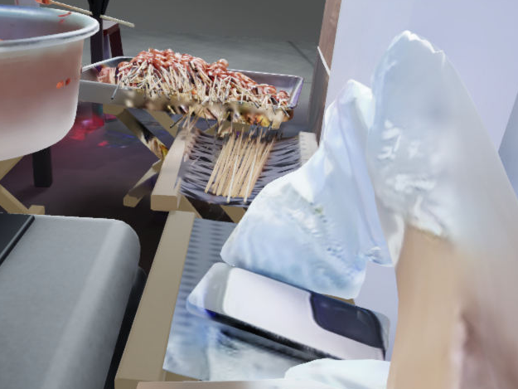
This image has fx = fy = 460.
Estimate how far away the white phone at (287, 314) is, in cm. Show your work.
Actual size ≈ 17.0 cm
Edge pixels: (197, 284), (387, 347)
Apparent size = √((387 − 197)² + (347 − 284)²) = 200 px
Depth = focal length × actual size ÷ apparent size = 460 × 17.0 ÷ 200 = 39.1 cm
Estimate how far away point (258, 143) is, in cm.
79.2
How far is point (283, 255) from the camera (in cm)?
44.7
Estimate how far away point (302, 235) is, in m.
0.442
